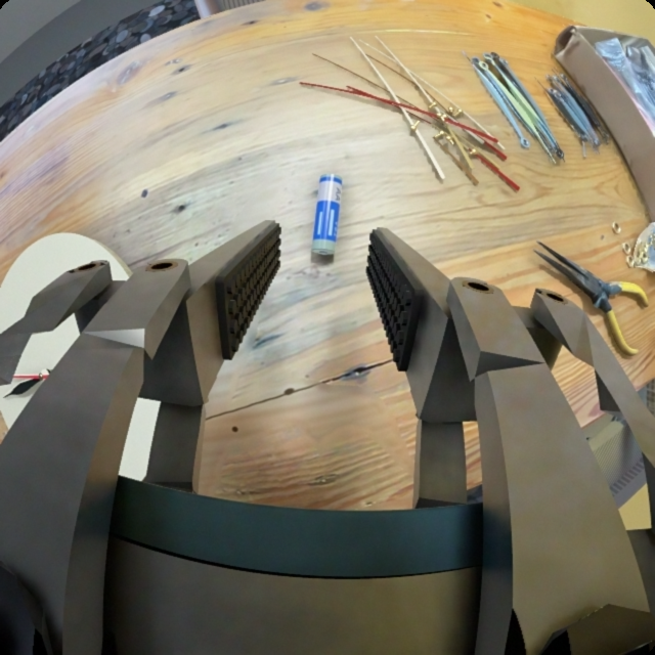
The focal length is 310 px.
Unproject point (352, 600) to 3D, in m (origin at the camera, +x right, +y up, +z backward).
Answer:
(0.001, -0.015, -0.013)

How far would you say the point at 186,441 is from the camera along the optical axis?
4.9cm

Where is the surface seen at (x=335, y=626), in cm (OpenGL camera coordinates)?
(0.0, -1.6, -1.2)

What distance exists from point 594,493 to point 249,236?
3.85 inches

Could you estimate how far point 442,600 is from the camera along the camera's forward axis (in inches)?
0.50

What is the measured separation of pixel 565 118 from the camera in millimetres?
184

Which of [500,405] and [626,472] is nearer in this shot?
[500,405]

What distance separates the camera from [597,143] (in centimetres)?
18.2

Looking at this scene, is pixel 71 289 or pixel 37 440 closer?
pixel 37 440

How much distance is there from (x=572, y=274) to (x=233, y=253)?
233mm

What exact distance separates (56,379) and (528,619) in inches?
1.45

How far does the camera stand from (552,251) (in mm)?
182

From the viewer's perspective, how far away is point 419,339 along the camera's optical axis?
0.063 meters

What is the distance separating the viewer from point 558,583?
0.030 ft

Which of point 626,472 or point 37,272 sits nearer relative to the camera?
point 37,272

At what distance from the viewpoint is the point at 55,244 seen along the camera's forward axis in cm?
16.2

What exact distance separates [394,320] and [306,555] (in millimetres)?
63

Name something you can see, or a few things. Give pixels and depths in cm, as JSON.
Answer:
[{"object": "yellow handled pliers", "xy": [602, 298], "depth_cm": 18.3}, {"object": "blue battery", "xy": [330, 210], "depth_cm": 17.3}]
